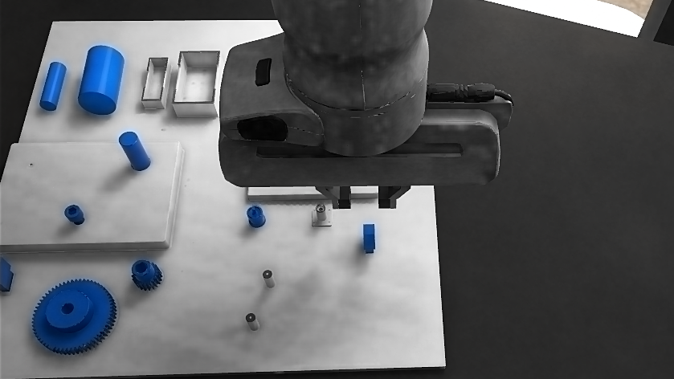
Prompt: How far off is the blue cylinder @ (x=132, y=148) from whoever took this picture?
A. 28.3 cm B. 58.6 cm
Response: B

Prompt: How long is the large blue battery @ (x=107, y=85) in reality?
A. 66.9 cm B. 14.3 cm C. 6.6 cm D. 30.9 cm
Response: C

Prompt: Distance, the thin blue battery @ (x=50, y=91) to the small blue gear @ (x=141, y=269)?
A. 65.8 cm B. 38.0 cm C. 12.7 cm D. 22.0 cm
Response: D

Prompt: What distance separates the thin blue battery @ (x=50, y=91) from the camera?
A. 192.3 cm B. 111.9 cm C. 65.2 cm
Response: C

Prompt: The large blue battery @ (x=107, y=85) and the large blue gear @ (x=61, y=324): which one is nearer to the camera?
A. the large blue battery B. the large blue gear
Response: B

